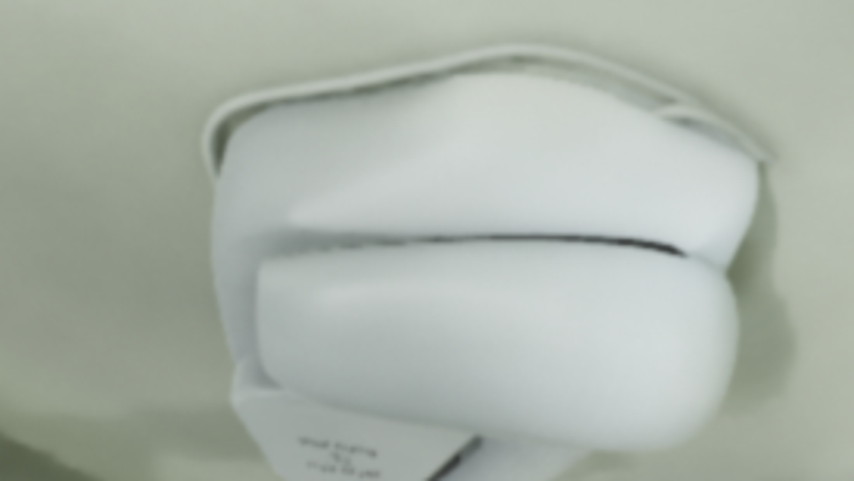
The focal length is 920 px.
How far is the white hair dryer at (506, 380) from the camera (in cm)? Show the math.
Actual size ~ 13.4 cm
Opposite edges: (292, 393), (732, 367)
Apparent size = sqrt((732 - 292)**2 + (393 - 367)**2) = 441 px
Distance = focal length * actual size / apparent size = 920 * 13.4 / 441 = 28.0 cm
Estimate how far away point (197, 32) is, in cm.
26.6
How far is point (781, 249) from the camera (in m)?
0.341
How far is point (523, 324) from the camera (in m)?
0.255
